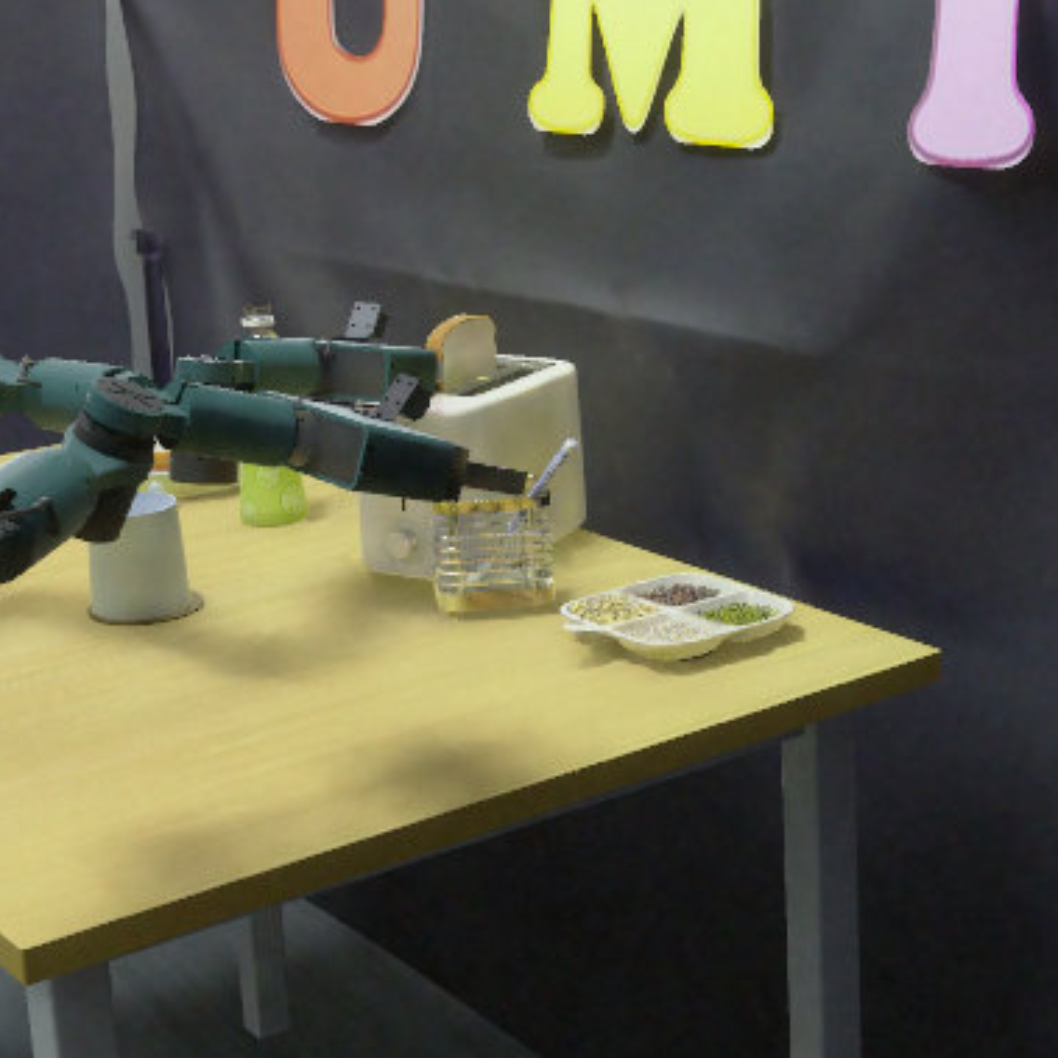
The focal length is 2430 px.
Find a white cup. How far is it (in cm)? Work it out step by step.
Location: (132, 590)
Endpoints: (89, 558), (183, 545)
Apparent size = sqrt((183 - 89)**2 + (558 - 545)**2) = 95 px
Actual size ~ 8.0 cm
Distance from the camera = focal length * actual size / apparent size = 2430 * 8.0 / 95 = 204.6 cm
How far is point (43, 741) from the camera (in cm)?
181.8
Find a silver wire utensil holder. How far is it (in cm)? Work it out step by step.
Location: (503, 579)
Endpoints: (488, 499), (498, 608)
Apparent size = sqrt((498 - 488)**2 + (608 - 499)**2) = 109 px
Actual size ~ 9.5 cm
Distance from the camera = focal length * actual size / apparent size = 2430 * 9.5 / 109 = 211.8 cm
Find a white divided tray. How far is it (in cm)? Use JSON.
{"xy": [699, 646], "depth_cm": 190.9}
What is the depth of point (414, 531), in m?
2.131
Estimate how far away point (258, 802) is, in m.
1.682
